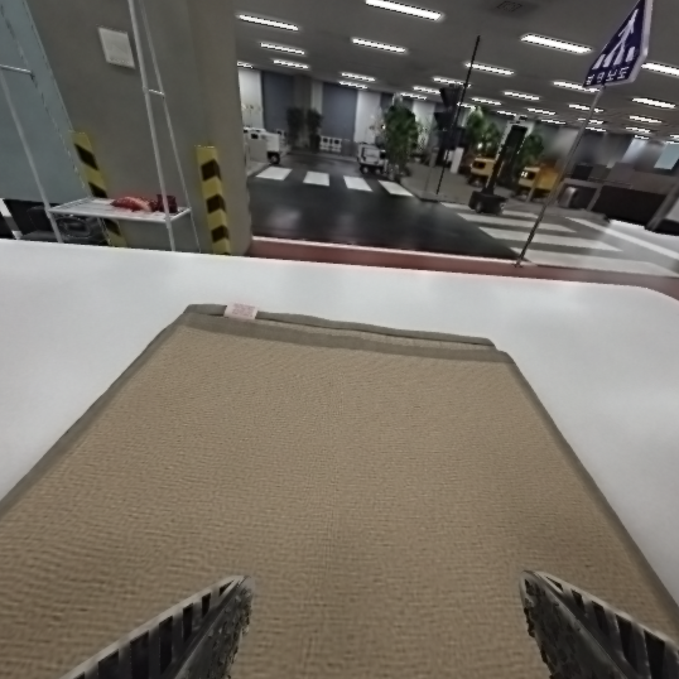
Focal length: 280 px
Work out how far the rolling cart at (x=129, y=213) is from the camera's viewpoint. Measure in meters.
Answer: Somewhere near 1.538 meters.
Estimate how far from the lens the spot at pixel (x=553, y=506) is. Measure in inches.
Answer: It's about 6.4 inches away.
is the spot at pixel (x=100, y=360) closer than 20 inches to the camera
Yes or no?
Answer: yes
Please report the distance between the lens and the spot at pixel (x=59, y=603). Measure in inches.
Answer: 4.9 inches, roughly.
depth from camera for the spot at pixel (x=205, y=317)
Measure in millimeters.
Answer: It's roughly 269 millimeters from the lens.
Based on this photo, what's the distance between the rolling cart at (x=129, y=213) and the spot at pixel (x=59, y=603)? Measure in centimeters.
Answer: Just about 189.0 centimeters.
